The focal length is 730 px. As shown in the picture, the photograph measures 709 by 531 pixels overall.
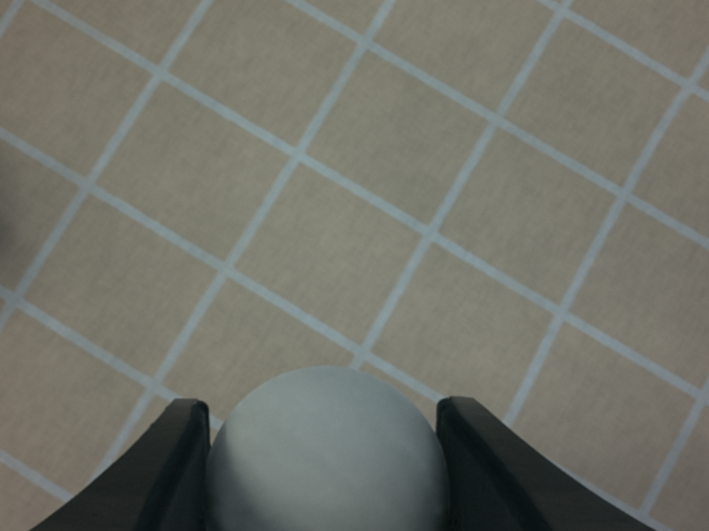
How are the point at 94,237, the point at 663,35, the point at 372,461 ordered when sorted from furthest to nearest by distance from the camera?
1. the point at 663,35
2. the point at 94,237
3. the point at 372,461

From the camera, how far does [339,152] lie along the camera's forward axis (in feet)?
0.73

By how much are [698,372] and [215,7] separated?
0.18 metres

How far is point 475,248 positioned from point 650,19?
93mm

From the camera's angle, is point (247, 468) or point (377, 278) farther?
point (377, 278)

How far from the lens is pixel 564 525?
8.4cm

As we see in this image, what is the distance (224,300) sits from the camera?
0.22 meters

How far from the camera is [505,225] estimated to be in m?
0.23

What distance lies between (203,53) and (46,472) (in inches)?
5.24

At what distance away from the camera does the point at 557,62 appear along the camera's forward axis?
0.761ft

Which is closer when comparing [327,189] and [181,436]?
[181,436]

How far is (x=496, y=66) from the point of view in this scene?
230 millimetres

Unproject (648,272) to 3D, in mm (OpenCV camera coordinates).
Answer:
(89, 2, 229)

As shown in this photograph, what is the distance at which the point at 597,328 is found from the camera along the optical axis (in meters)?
0.23

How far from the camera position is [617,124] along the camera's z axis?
0.761 ft

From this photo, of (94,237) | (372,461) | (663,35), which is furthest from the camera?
(663,35)

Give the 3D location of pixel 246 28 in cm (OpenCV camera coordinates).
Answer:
(-3.3, -7.3, 22.4)

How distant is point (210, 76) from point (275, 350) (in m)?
0.09

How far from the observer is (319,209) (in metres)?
0.22

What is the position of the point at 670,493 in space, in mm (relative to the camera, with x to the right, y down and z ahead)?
(94, 68, 223)

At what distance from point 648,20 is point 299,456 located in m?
0.20

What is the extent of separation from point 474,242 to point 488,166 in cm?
2.4

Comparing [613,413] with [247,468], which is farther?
[613,413]
